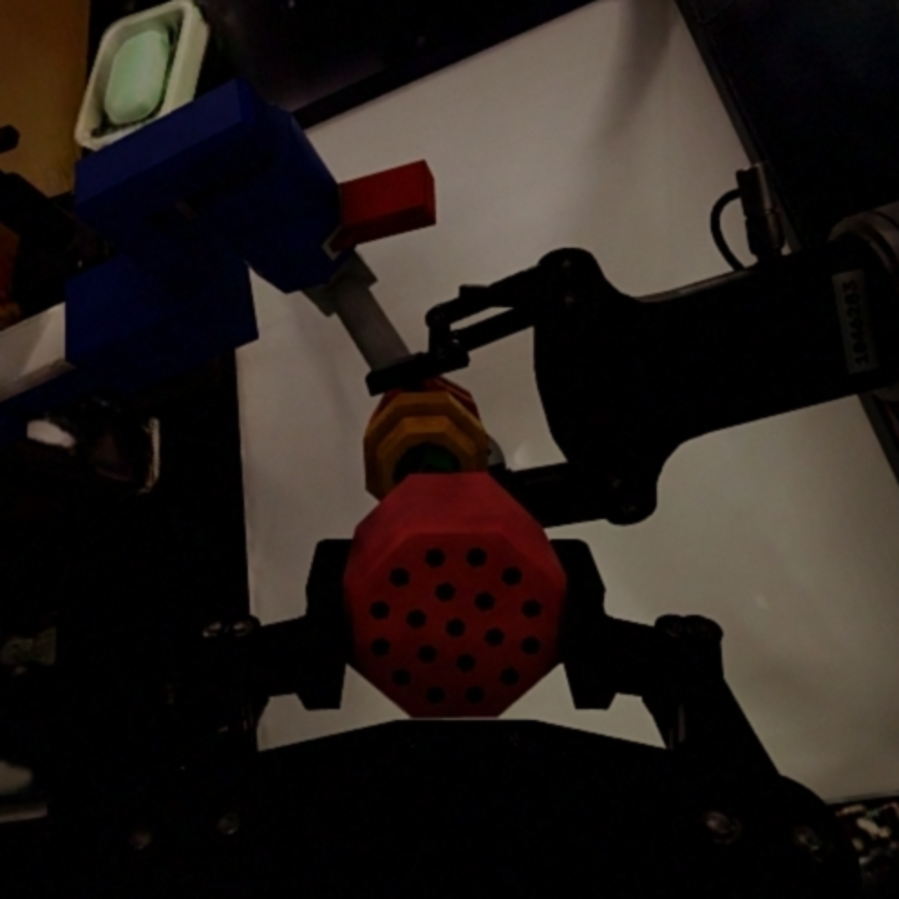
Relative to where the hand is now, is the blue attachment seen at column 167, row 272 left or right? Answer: Left.
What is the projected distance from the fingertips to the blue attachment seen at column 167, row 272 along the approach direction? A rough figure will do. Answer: 14 cm.
